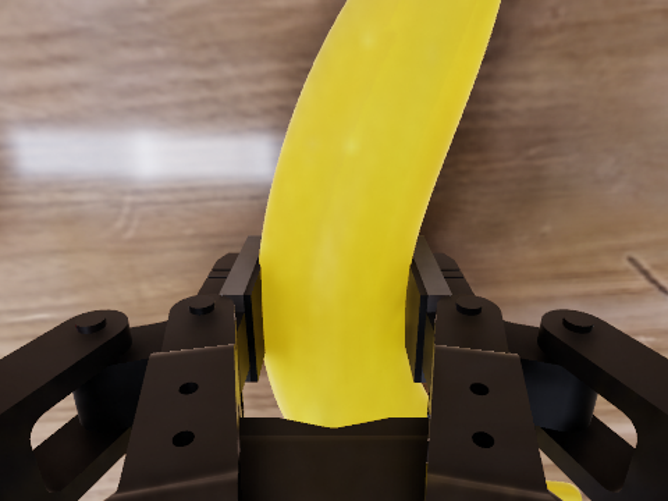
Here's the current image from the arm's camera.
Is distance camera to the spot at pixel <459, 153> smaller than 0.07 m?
no

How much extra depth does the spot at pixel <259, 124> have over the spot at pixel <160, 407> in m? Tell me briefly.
The spot at pixel <259, 124> is farther by 0.070 m.

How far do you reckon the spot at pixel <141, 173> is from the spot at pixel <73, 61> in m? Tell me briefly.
The distance is about 0.031 m.

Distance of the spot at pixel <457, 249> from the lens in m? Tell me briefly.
Estimated at 0.146 m.

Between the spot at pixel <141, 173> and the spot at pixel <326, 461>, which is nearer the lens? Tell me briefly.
the spot at pixel <326, 461>

